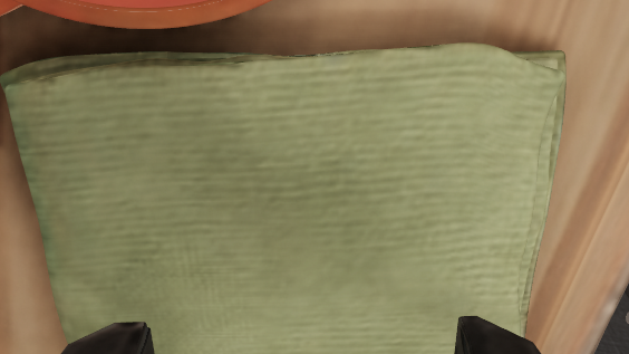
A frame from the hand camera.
Operator: Looking at this photo, what's the depth of pixel (428, 337)?
Robot: 13.3 cm.
Operator: distance camera pixel (151, 218)
Robot: 12.2 cm.
Operator: Tell me which of pixel (468, 300) and pixel (470, 46) is more distant from the lens.
Robot: Pixel (468, 300).
Operator: Length of the straight line joining pixel (468, 300) and pixel (428, 337)?
Robot: 1.2 cm.
Operator: So how far away from us is pixel (509, 6) in this picture?
Robot: 11.6 cm.
